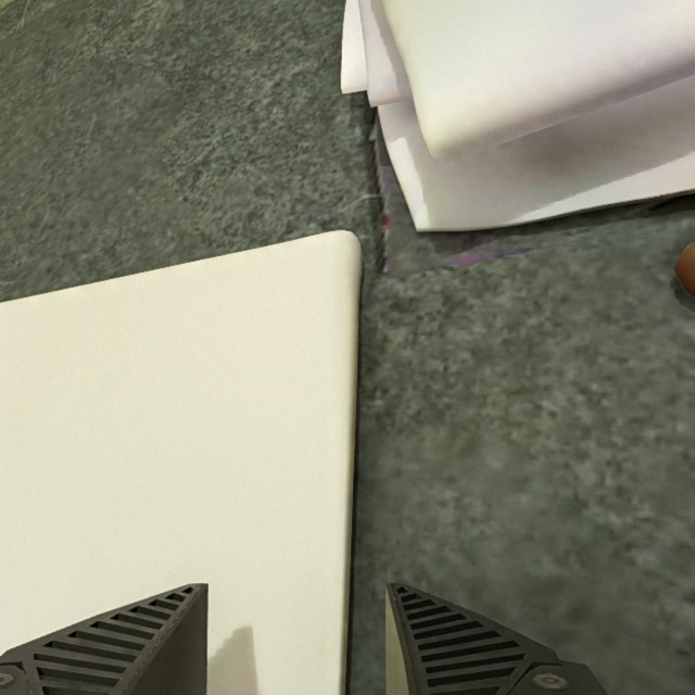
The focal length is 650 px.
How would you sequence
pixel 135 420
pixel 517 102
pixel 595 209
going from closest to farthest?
pixel 517 102, pixel 595 209, pixel 135 420

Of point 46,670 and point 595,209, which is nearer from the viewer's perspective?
point 46,670

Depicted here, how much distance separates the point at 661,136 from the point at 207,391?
157 mm

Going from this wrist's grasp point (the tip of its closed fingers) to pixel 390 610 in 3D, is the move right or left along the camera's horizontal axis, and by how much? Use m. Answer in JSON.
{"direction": "right", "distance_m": 0.020}

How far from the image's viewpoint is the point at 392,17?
0.189m

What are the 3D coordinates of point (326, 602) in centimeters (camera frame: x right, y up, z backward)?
(-0.6, -6.7, -17.0)

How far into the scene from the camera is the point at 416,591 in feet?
0.457

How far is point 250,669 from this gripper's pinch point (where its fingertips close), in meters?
0.036

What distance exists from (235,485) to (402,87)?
136 mm

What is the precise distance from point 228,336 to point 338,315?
3.9 centimetres

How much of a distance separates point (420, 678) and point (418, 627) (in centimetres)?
2.3

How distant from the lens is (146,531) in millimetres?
200

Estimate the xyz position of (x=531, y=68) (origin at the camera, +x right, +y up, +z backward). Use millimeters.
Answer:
(47, 70, -164)

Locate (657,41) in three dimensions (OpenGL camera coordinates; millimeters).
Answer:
(74, 73, -156)

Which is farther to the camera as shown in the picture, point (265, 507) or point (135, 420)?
point (135, 420)

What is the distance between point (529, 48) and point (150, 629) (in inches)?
6.27

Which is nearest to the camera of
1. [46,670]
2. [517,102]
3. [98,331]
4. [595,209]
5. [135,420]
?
[46,670]

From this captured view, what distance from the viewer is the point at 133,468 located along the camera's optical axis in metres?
0.211

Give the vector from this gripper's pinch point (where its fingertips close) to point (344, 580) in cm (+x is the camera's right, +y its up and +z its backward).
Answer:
(1.1, 0.4, -2.8)

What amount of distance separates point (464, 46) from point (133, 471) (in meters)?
0.161

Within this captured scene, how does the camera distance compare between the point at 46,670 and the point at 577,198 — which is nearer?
the point at 46,670

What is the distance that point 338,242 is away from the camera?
212 millimetres

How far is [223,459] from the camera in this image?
19.7 centimetres

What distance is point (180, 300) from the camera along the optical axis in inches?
9.02

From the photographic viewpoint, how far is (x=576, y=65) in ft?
0.530

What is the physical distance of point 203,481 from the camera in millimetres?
197

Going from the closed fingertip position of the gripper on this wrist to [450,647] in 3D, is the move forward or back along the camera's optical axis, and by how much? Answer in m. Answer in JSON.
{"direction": "back", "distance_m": 0.035}
